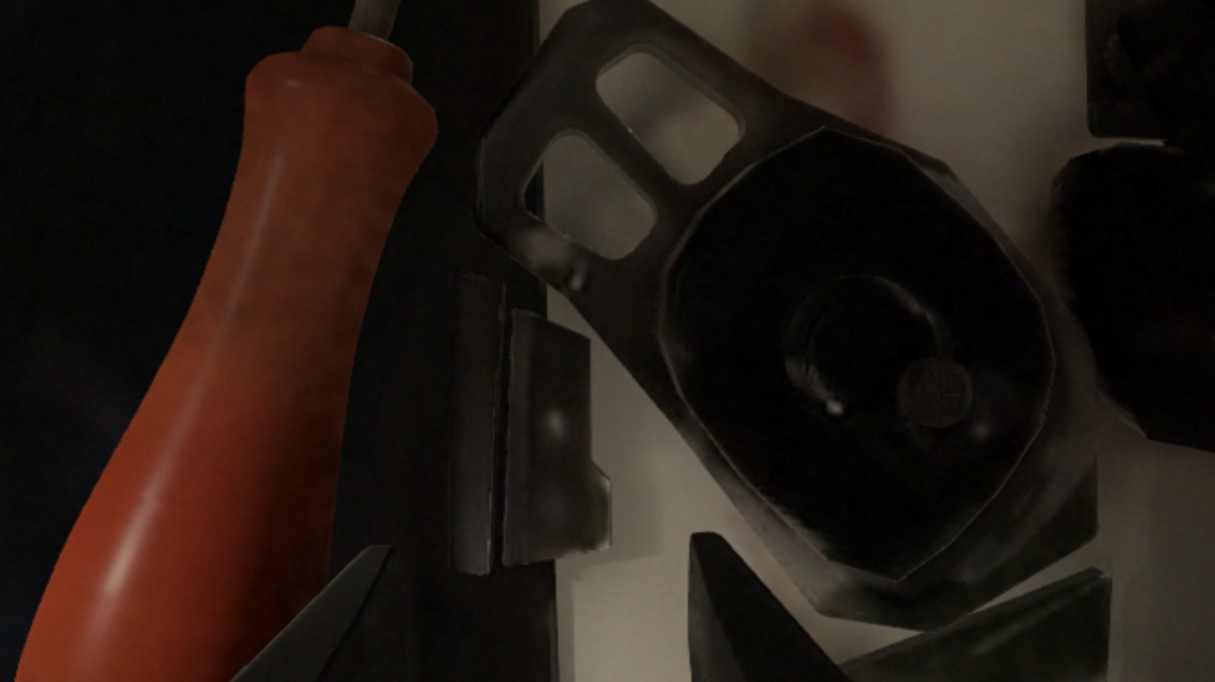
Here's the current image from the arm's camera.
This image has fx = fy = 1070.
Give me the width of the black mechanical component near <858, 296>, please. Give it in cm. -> 5.0 centimeters.
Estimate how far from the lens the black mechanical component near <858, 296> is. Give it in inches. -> 4.9 inches.
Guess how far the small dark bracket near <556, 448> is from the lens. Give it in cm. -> 13.8 centimeters.
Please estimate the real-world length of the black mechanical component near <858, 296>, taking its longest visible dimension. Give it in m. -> 0.095 meters.
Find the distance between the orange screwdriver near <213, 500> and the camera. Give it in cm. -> 11.3 centimeters.
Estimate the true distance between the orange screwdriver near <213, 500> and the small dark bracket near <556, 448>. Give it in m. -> 0.042 meters.
